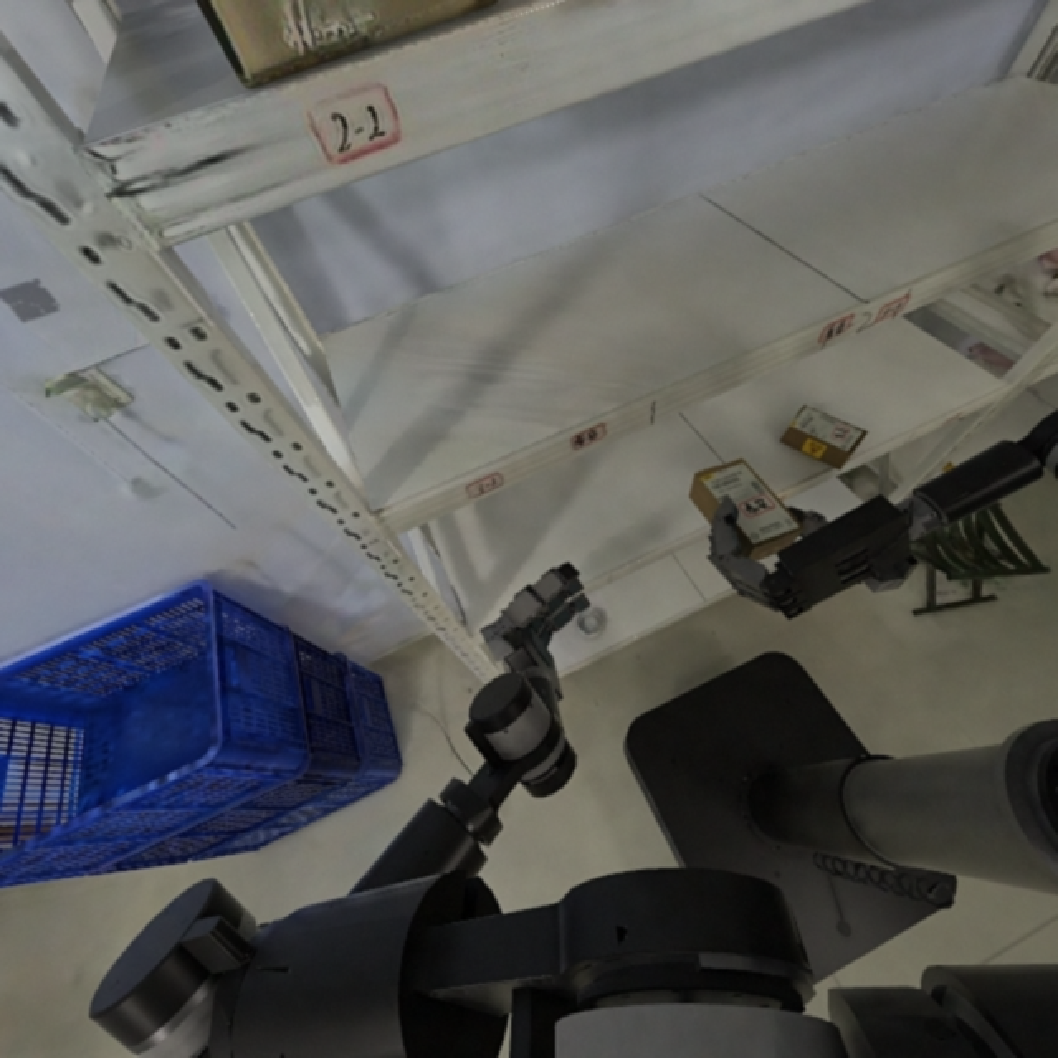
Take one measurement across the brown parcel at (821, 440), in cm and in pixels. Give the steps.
Real size ≈ 10.0 cm
Edges: (814, 457), (832, 416)
Apparent size = sqrt((832 - 814)^2 + (457 - 416)^2) = 45 px
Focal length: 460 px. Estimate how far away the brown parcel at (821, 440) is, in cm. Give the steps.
Distance from the camera = focal length * real size / apparent size = 460 * 10.0 / 45 = 102.2 cm
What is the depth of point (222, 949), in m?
0.261
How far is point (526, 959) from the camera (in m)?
0.185
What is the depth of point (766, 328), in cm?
61.4
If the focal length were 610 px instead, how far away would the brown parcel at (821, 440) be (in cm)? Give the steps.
Distance from the camera = focal length * real size / apparent size = 610 * 10.0 / 45 = 135.6 cm
